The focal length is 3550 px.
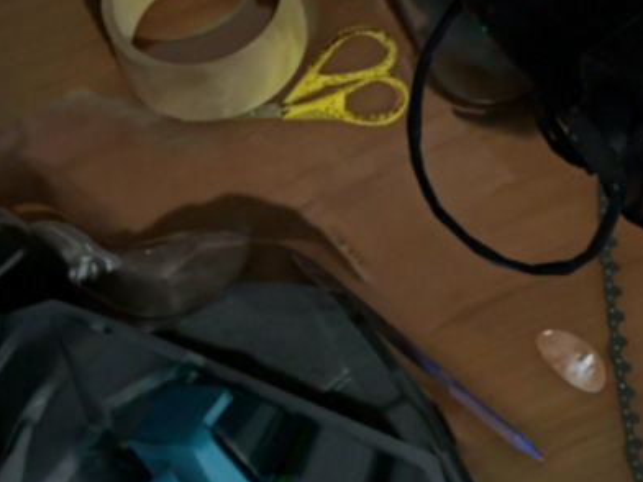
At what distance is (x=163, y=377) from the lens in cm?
142.6

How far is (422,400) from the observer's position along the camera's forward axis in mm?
1507

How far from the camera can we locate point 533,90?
121.6cm

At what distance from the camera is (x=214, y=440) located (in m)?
1.355

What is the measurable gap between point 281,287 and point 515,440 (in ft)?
0.399

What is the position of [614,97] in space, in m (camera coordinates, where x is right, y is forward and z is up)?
(0.095, 1.150, 0.046)

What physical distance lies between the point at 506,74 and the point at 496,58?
1.7 cm

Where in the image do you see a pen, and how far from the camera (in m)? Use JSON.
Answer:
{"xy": [381, 323], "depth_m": 1.562}

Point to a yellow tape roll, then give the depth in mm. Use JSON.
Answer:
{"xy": [163, 86], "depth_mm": 1609}

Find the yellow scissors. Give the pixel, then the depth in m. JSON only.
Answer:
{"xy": [309, 81], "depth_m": 1.631}

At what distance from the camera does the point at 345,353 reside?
148.9cm

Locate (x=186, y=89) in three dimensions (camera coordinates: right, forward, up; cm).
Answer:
(-6.1, 160.7, 6.9)

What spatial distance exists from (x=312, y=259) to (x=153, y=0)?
0.164 metres

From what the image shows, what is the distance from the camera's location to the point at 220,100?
1.615 m

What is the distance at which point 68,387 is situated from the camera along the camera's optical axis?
4.798 feet

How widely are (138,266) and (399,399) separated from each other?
0.161 metres

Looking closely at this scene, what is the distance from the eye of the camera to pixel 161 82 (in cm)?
160.7
